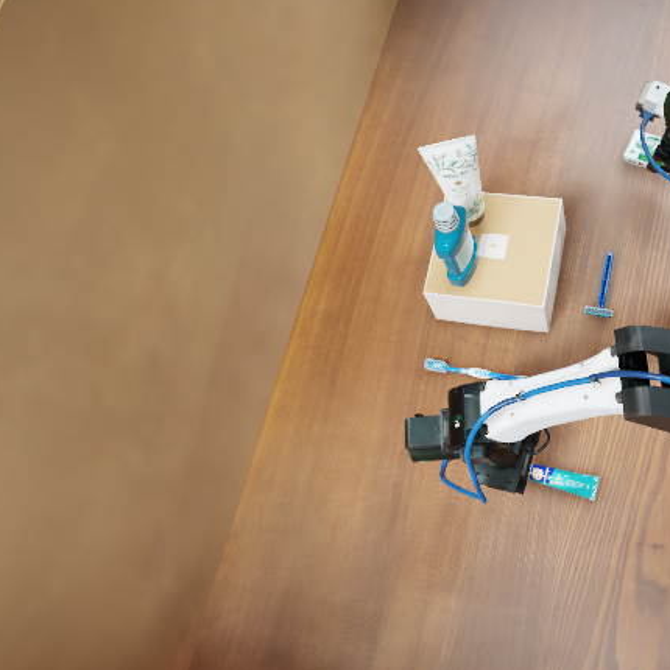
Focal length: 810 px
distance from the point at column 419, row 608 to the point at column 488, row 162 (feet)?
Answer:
~2.4 feet
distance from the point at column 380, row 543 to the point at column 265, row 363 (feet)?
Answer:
~1.1 feet
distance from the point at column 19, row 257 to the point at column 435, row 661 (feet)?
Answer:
~2.5 feet
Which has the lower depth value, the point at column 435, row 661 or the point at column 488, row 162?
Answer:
The point at column 435, row 661
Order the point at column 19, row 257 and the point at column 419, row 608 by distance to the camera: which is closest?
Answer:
The point at column 19, row 257
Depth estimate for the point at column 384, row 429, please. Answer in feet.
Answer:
~4.2 feet
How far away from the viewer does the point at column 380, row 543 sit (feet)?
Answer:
~4.0 feet
